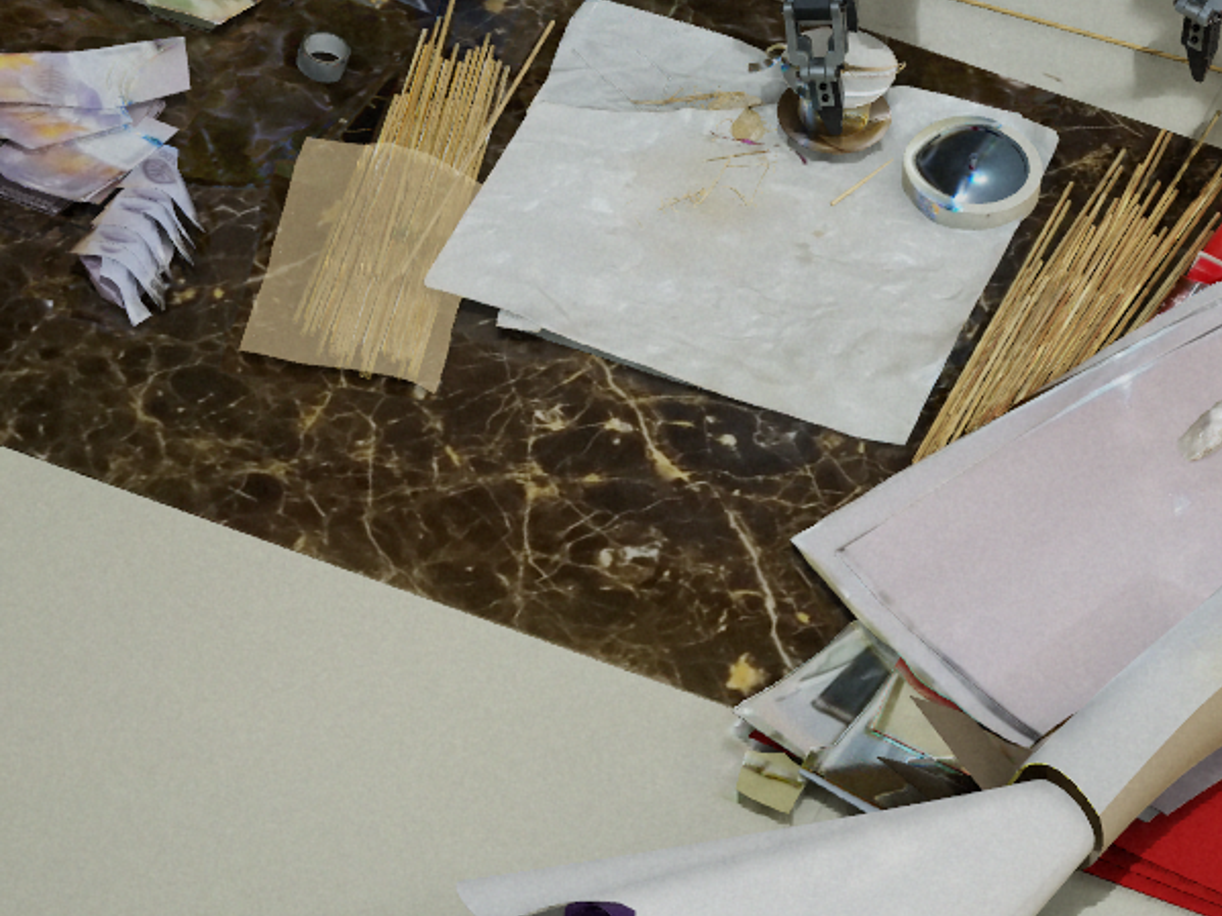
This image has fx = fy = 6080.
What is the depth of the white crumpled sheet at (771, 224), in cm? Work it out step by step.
Real size: about 33.1 cm
Endpoints: (508, 143), (982, 289)
Size in the image = sqrt((982 - 508)^2 + (289 - 143)^2) = 496 px
Depth = focal length * real size / size in the image = 6080 * 33.1 / 496 = 405.7 cm
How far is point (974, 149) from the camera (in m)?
4.019
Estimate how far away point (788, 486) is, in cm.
381.1
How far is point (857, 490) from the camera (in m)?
3.814
